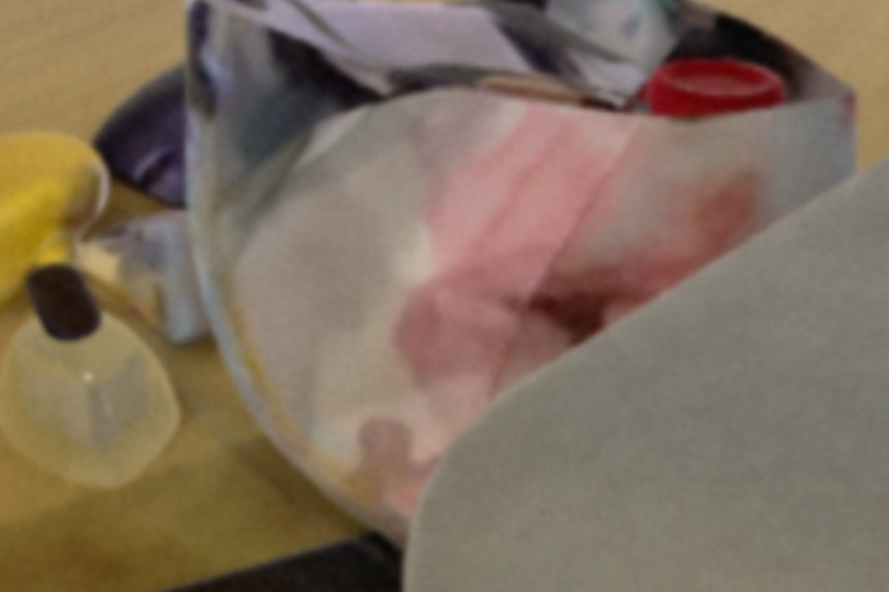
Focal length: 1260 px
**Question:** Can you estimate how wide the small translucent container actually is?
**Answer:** 0.08 m.

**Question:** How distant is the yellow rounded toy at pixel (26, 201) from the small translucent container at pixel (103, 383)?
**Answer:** 0.18 m.

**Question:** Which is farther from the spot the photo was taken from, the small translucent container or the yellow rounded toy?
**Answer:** The yellow rounded toy.

